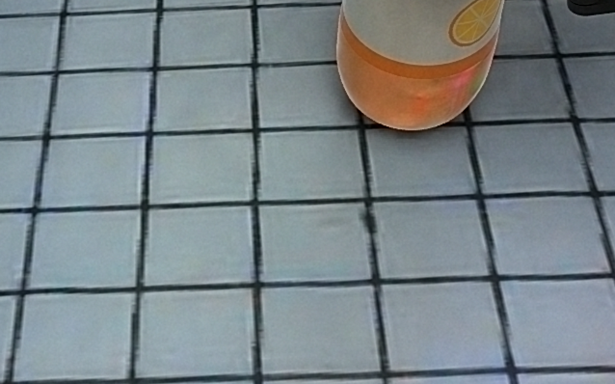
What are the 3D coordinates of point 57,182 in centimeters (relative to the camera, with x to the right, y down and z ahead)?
(-10.9, -0.4, 35.1)

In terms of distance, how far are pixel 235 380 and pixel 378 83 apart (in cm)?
13.0

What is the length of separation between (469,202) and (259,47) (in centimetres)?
12.5

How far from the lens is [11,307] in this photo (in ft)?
1.05

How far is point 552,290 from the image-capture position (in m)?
0.33

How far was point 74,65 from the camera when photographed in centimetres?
38.6

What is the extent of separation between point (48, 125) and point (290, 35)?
12.3 cm

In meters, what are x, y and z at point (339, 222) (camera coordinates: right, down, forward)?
(0.013, 0.013, 0.344)

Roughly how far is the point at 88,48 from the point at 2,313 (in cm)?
13.9

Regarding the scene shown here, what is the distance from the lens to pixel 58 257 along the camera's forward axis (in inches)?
13.10

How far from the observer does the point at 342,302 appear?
12.81 inches

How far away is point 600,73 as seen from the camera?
388mm

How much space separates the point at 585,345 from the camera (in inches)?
12.54

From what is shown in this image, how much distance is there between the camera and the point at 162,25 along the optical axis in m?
0.40

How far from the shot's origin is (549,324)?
0.32 metres

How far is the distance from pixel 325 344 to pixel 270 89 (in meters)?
0.13

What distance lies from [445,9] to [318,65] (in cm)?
10.5

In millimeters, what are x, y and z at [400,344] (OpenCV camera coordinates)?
(35, 59, 317)
